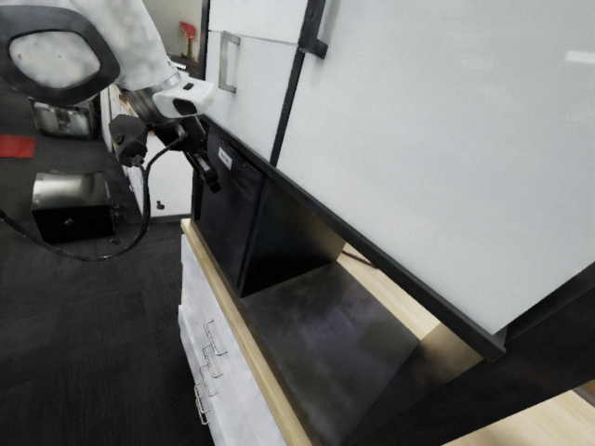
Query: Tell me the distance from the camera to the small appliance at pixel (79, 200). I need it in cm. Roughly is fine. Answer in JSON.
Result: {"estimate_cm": 150}
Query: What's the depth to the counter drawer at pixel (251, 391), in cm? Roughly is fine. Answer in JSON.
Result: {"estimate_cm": 49}
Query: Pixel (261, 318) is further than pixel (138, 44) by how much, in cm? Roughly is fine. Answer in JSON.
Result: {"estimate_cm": 25}
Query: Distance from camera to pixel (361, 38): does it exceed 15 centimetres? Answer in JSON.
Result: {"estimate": true}
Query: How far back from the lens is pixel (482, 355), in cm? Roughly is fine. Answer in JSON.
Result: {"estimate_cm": 17}
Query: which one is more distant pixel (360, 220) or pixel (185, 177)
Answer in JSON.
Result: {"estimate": "pixel (185, 177)"}
